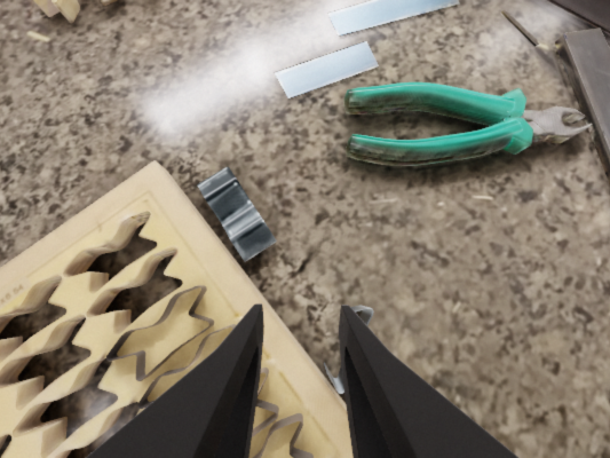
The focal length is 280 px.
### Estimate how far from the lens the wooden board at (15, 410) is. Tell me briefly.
0.147 metres, roughly.

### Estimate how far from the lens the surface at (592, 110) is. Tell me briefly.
0.202 metres, roughly.

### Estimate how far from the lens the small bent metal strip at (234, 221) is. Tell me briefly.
0.180 metres, roughly.

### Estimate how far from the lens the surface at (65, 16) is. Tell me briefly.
0.210 metres, roughly.

